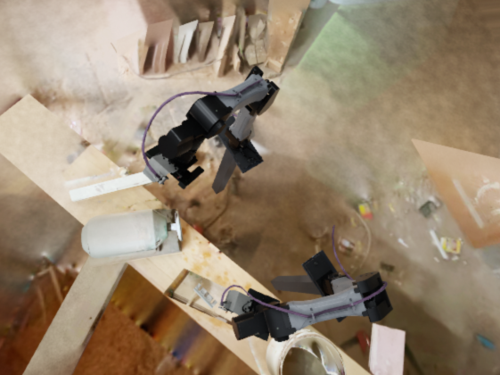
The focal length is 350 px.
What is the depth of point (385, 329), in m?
1.24
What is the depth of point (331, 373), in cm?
106.3
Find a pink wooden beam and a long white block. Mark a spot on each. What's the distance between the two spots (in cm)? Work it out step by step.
Pink wooden beam: at (383, 355), depth ≈ 121.4 cm
Long white block: at (114, 187), depth ≈ 120.4 cm
Difference across the image ≈ 109.6 cm
Depth difference = 121.4 - 120.4 = 1.0 cm
Total distance = sqrt(difference across the image^2 + depth difference^2) = sqrt(109.6^2 + 1.0^2) = 109.6 cm
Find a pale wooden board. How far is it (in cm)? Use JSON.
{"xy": [182, 287], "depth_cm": 115.1}
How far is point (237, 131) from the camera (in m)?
1.19
